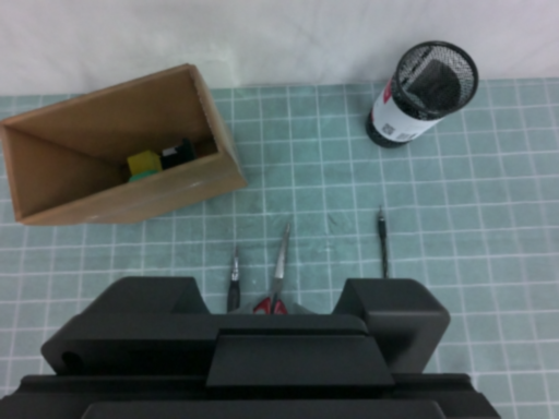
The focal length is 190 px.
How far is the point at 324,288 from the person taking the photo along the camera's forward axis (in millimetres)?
282

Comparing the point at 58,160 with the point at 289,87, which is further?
the point at 289,87

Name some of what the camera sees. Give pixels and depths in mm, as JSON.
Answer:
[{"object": "brown cardboard box", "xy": [60, 153], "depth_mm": 221}, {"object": "black handled screwdriver", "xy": [233, 287], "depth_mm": 268}, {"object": "red handled scissors", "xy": [266, 304], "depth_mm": 271}, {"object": "black mesh pen holder", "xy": [402, 127], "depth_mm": 248}]

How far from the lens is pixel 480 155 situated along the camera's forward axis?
30.1 centimetres

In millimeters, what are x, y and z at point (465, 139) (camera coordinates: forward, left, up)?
(305, -295, 112)

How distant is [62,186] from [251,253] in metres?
0.231

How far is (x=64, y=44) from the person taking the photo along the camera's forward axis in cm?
24.4

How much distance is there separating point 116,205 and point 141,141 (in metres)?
0.114

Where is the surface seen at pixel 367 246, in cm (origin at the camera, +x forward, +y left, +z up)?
(28.8, -13.2, -5.5)

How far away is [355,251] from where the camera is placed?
11.30 inches

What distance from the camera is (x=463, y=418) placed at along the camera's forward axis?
3.0cm

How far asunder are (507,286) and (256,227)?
1.226ft

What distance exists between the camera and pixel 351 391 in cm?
3.0

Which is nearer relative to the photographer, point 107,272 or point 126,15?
point 126,15

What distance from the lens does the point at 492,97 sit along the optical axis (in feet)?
1.025

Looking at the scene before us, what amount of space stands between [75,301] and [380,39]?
1.844ft

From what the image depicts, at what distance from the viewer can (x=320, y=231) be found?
29.2cm

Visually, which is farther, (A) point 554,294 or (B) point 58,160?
(A) point 554,294
